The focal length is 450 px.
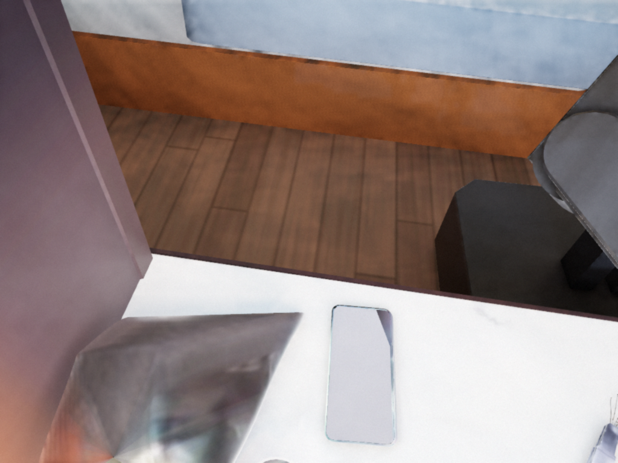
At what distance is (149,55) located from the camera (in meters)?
1.588

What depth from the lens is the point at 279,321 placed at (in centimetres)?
52.4

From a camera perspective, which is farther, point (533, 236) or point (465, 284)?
point (533, 236)

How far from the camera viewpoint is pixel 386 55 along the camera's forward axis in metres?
1.469

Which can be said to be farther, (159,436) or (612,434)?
(612,434)

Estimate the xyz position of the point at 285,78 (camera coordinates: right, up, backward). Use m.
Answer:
(-0.082, 0.542, -1.588)

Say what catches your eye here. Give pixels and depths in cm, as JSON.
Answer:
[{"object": "phone", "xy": [356, 407], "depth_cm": 51.6}]

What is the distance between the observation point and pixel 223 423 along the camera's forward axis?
0.431 m

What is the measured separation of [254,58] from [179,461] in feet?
4.604

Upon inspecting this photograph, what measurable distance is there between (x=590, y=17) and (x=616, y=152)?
1181 mm

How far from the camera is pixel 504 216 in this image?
3.842 ft

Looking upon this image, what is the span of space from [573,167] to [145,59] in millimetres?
1540

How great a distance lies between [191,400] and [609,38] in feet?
5.057

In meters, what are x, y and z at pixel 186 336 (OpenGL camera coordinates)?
(-0.130, -0.111, -0.476)

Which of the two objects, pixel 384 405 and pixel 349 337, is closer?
pixel 384 405

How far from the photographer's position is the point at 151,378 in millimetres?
443

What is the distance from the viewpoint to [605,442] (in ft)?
1.649

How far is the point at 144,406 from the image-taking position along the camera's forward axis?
429 millimetres
